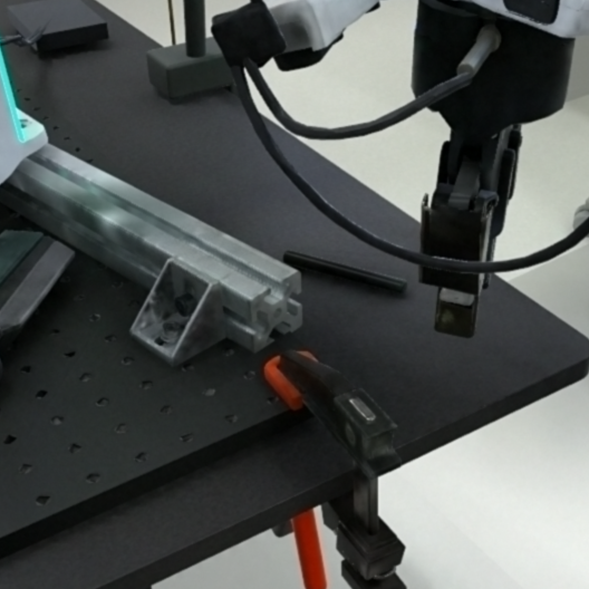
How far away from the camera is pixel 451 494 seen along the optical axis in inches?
57.96

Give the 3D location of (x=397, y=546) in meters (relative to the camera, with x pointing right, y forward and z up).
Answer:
(0.053, 0.477, -0.130)

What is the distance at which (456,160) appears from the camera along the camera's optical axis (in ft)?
1.414

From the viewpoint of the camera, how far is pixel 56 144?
0.774 metres

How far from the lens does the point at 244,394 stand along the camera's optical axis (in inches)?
19.82

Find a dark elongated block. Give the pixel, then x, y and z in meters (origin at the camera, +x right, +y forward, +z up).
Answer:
(17, 280), at (-0.165, 0.564, 0.008)

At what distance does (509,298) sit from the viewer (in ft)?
1.960

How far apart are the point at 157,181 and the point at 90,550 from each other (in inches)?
14.71

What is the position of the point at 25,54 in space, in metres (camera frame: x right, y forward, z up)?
(-0.282, 0.996, 0.252)

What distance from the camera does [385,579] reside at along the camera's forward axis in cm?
49.3

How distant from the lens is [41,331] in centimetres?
56.0

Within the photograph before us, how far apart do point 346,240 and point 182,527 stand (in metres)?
0.277

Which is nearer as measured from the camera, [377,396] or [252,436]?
[252,436]

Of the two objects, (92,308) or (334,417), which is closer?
(334,417)

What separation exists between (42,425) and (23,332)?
0.287 ft

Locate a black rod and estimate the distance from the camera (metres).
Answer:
(305, 260), 0.626 metres

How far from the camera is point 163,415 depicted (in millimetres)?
493

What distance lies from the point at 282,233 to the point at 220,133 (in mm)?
183

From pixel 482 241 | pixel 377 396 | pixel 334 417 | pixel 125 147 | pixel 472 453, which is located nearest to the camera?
pixel 482 241
